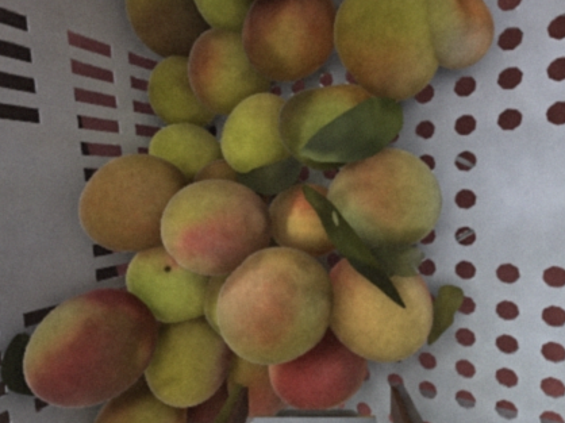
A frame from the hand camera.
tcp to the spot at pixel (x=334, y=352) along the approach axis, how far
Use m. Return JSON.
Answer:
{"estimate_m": 0.012}
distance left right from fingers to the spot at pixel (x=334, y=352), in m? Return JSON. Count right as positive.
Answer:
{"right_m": 0.008}
